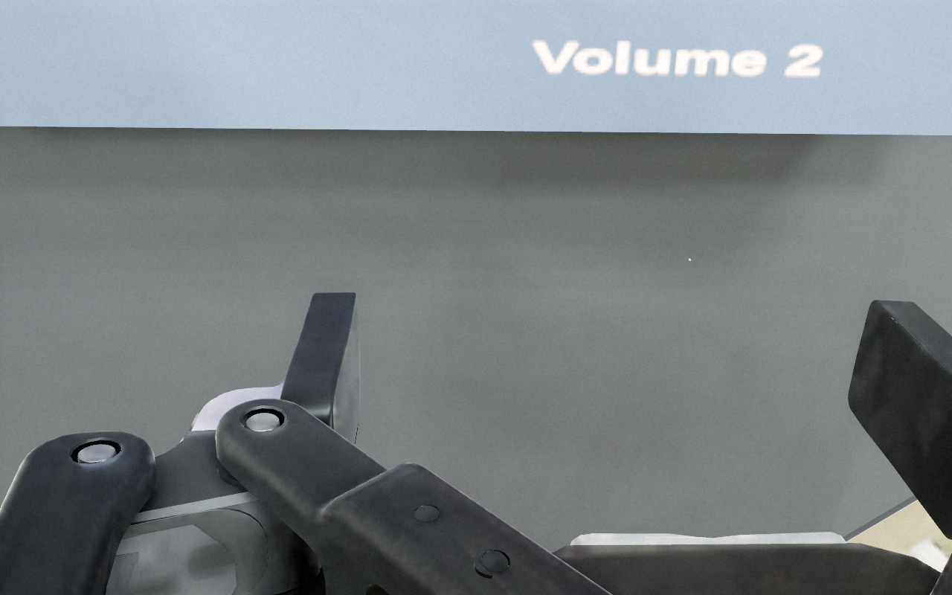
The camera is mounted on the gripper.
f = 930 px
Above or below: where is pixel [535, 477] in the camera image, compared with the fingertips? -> below
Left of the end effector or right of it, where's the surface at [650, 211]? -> right
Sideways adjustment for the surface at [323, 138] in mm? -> left: 55 mm
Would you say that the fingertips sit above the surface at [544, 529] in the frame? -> yes
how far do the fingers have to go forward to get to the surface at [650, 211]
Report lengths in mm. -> 61 mm
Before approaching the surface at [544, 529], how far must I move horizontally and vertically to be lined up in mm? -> left: 0 mm, then down: 98 mm
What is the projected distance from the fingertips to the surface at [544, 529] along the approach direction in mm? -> 59 mm
